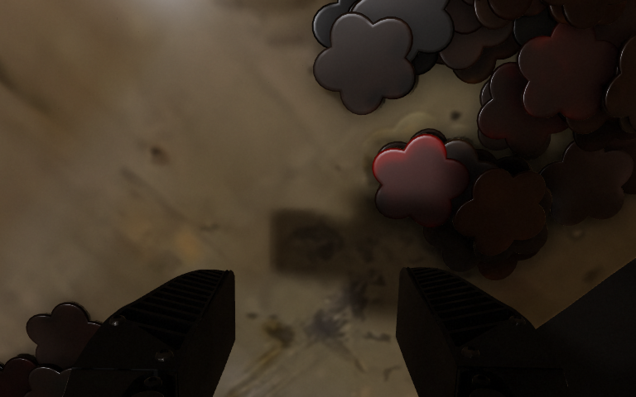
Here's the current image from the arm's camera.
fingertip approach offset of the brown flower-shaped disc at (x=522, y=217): 5.9 cm.
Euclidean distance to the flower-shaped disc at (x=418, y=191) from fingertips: 7.7 cm.
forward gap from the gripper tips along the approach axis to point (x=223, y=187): 7.3 cm.
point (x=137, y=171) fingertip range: 11.0 cm.
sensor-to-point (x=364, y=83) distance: 22.5 cm.
